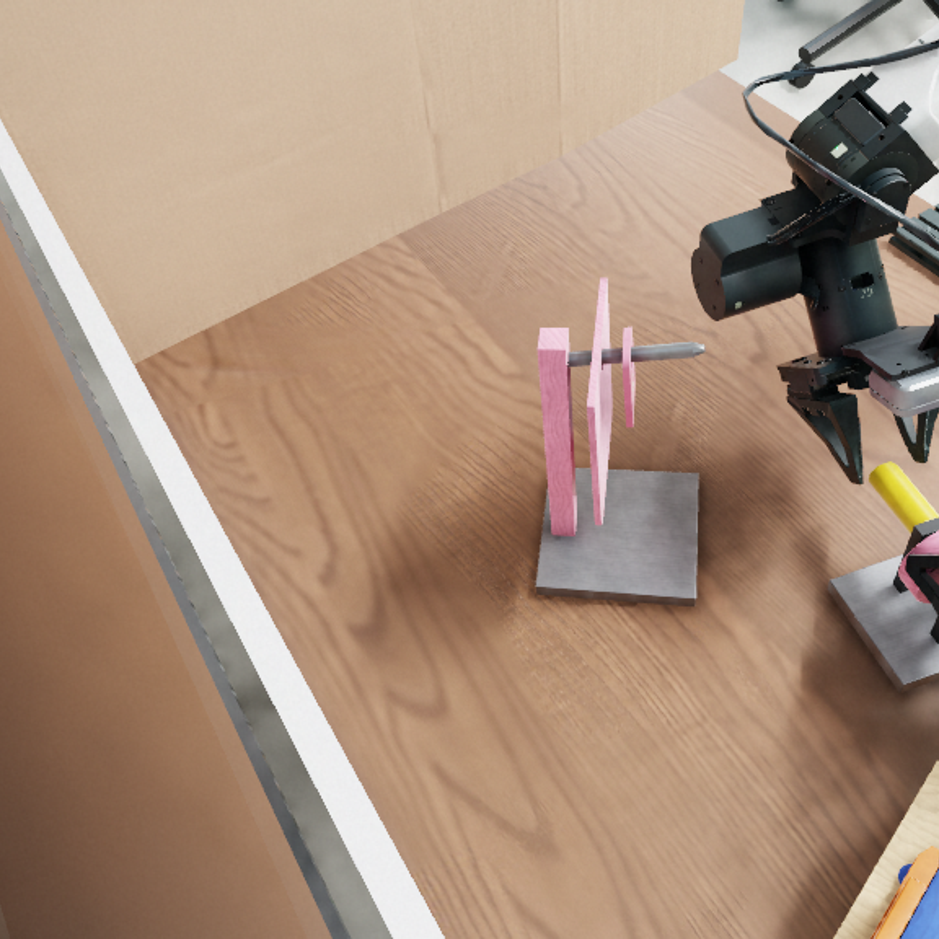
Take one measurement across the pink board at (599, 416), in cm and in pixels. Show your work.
True size ≈ 18.5 cm
Opposite edges: (599, 279), (599, 524)
Apparent size = 524 − 279 = 245 px
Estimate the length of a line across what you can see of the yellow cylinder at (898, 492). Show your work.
True size ≈ 5.5 cm
Opposite edges: (878, 466), (922, 521)
Apparent size = √((922 − 878)² + (521 − 466)²) = 70 px
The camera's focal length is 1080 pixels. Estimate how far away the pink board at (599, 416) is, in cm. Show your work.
Distance = focal length × true size / apparent size = 1080 × 18.5 / 245 = 81.6 cm
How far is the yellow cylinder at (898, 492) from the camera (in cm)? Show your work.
Distance = focal length × true size / apparent size = 1080 × 5.5 / 70 = 84.9 cm
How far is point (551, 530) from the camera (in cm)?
94.6
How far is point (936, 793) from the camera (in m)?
0.694
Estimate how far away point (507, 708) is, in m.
0.877
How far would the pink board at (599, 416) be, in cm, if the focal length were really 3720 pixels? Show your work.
Distance = focal length × true size / apparent size = 3720 × 18.5 / 245 = 280.9 cm
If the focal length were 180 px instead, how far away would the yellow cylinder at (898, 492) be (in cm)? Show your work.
Distance = focal length × true size / apparent size = 180 × 5.5 / 70 = 14.1 cm
